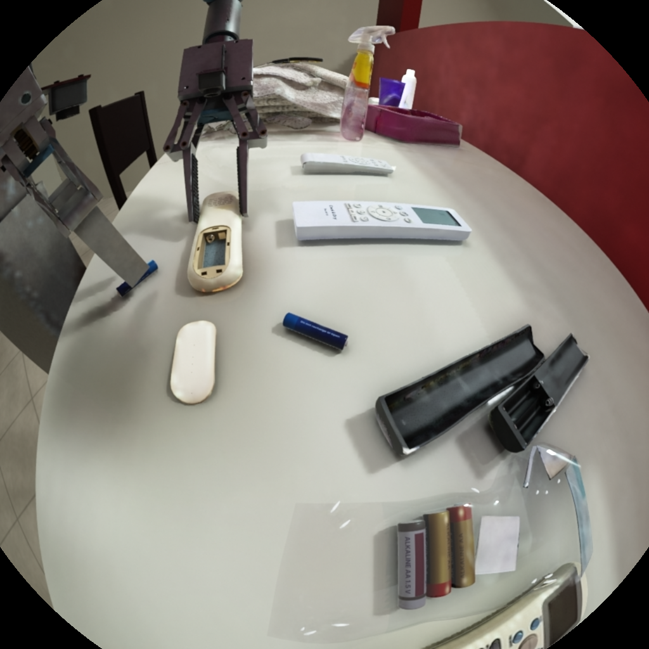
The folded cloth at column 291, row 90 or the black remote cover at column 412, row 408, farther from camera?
The folded cloth.
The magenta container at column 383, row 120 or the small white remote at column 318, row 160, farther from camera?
The magenta container.
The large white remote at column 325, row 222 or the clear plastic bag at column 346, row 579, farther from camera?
The large white remote.
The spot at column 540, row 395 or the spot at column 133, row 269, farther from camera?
The spot at column 133, row 269.
